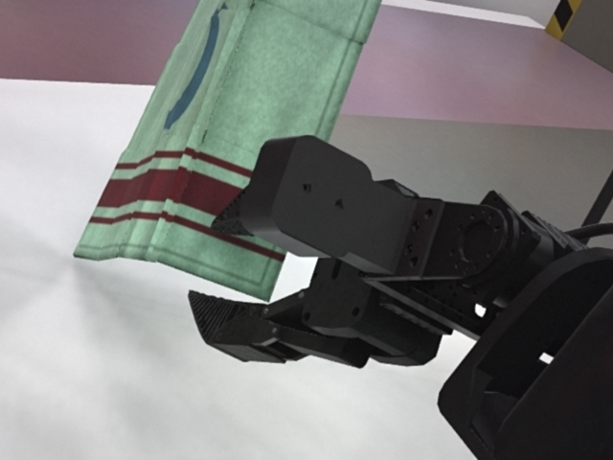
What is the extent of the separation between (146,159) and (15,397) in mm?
207

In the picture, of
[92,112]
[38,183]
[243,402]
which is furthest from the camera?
[92,112]

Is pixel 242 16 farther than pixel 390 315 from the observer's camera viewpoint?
Yes

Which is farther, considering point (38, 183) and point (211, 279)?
point (38, 183)

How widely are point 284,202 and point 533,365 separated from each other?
136 mm

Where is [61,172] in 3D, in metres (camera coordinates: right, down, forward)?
(-0.173, -0.041, 1.641)

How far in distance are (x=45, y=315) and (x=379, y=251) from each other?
36.4cm

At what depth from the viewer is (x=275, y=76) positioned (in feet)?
4.276

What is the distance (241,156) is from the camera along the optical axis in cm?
130.2

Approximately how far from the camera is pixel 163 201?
4.308 feet

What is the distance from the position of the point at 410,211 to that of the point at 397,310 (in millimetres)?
65

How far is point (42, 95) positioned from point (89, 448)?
597mm

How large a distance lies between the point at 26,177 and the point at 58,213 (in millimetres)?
49

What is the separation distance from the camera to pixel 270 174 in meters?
1.052

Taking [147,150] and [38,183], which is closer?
[147,150]

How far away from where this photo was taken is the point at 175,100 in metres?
1.379

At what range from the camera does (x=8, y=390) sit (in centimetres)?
125.7

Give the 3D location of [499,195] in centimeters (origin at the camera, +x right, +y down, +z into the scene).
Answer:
(8.8, -1.6, 105.8)

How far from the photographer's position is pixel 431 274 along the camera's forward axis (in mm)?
1060

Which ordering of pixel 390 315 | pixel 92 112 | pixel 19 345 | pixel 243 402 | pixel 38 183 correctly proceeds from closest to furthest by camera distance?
pixel 390 315, pixel 19 345, pixel 243 402, pixel 38 183, pixel 92 112

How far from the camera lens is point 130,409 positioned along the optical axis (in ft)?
4.311

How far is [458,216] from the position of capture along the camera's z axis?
3.485ft

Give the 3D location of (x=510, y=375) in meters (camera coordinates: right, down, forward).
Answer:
(0.092, 0.066, 1.047)
